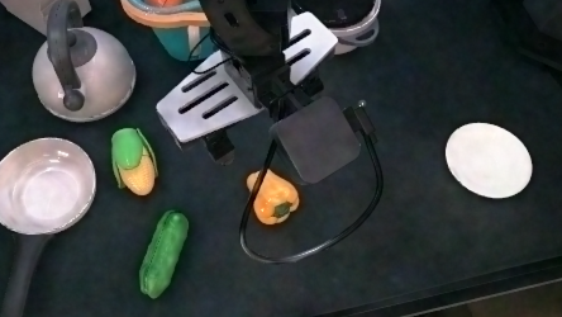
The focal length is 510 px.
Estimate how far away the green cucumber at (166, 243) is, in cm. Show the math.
True size ≈ 9.1 cm
Opposite edges: (148, 295), (178, 210)
Size in the image = √((178 - 148)² + (295 - 210)²) = 90 px
Depth = focal length × true size / size in the image = 510 × 9.1 / 90 = 51.6 cm
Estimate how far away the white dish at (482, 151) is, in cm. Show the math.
True size ≈ 9.8 cm
Opposite edges: (447, 160), (531, 160)
Size in the image = 531 - 447 = 84 px
Depth = focal length × true size / size in the image = 510 × 9.8 / 84 = 59.5 cm
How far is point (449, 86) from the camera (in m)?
0.659
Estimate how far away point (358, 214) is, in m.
0.576
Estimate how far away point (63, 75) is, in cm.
55.5
